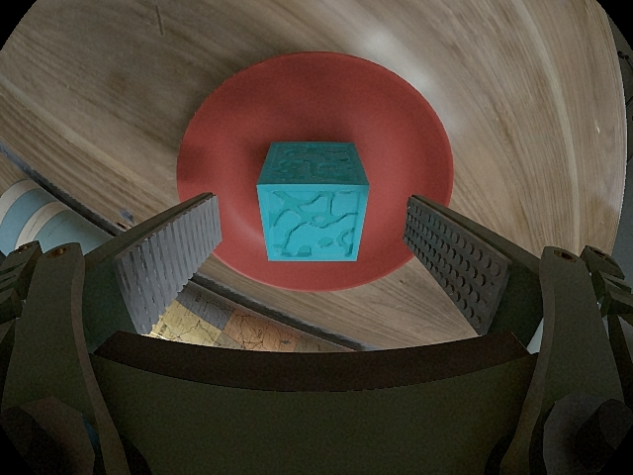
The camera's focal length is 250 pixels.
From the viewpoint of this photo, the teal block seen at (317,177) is 11.5 cm away.
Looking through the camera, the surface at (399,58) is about 11.3 cm away.
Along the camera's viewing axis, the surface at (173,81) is 11.6 cm out.
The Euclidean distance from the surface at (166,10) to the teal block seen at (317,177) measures 13.7 cm.
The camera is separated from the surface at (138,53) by 9.9 cm.
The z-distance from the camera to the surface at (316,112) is 13.4 cm.
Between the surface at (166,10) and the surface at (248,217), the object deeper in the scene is the surface at (248,217).
